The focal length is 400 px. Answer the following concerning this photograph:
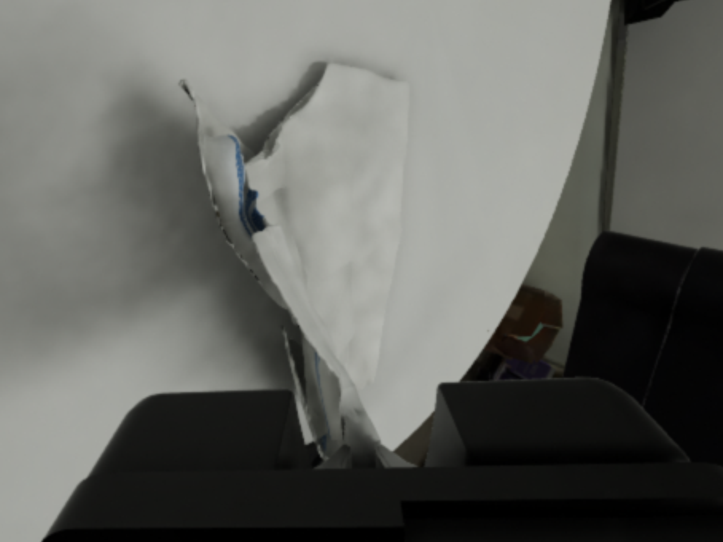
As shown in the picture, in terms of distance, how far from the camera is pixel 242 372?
0.881 ft

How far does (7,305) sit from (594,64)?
2.412 ft

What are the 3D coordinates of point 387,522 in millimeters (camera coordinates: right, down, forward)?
(2, 19, 33)

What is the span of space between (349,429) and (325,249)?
0.139m

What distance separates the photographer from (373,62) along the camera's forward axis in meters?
0.275

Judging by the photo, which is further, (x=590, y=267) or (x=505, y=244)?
(x=505, y=244)

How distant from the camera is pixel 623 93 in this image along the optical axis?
4.345ft

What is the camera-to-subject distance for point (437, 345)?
0.480 metres

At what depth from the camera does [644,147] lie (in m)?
1.408

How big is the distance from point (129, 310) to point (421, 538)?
206 mm

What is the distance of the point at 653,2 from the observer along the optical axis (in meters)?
1.047

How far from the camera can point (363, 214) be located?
0.938 ft

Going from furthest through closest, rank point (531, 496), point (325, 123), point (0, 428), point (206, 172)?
point (325, 123), point (0, 428), point (206, 172), point (531, 496)

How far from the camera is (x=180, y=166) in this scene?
0.193 metres

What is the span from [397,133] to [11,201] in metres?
0.235

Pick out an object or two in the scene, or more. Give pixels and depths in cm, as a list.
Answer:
- white cloth [330, 228]: 26.1 cm

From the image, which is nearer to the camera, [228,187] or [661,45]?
[228,187]

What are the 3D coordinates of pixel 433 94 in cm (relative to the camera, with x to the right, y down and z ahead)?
(5.9, -15.2, 33.9)
